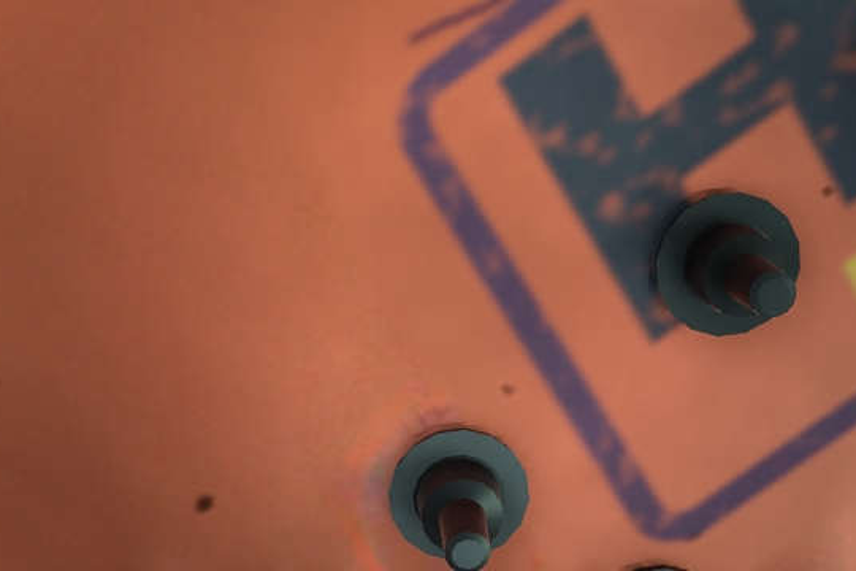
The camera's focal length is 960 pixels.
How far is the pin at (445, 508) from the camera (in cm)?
10.0
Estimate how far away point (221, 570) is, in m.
0.099
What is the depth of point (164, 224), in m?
0.090
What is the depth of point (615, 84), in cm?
9.0
